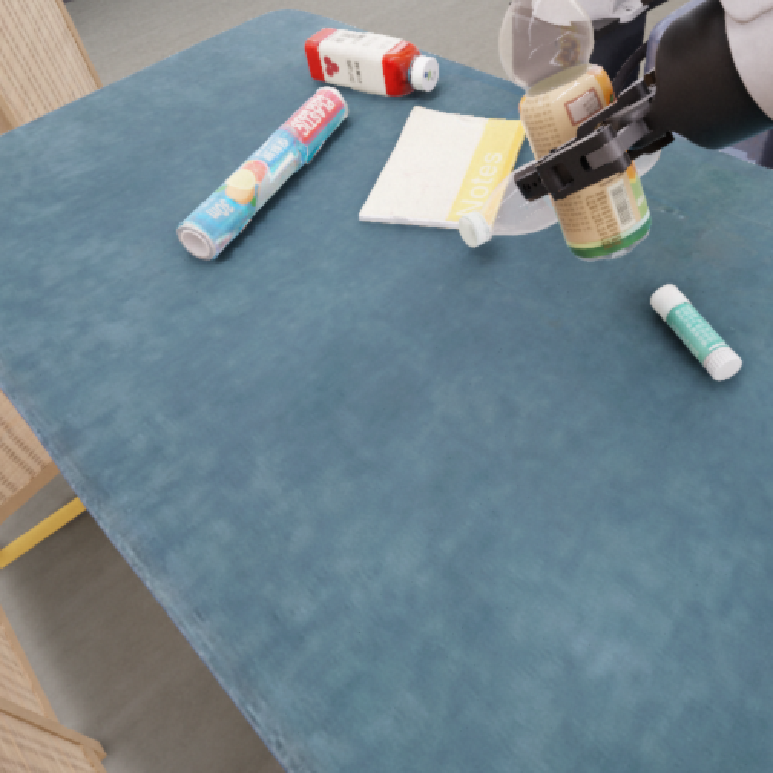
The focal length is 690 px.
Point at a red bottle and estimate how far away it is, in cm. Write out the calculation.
Pixel: (359, 72)
Edges: (355, 90), (366, 32)
Size in the image = √((366 - 355)² + (90 - 32)²) = 59 px
Actual size ≈ 7.4 cm
Depth = focal length · actual size / size in the image = 690 · 7.4 / 59 = 86.5 cm
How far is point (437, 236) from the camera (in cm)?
70.6
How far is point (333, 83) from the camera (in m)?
0.948
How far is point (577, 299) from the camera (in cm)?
62.2
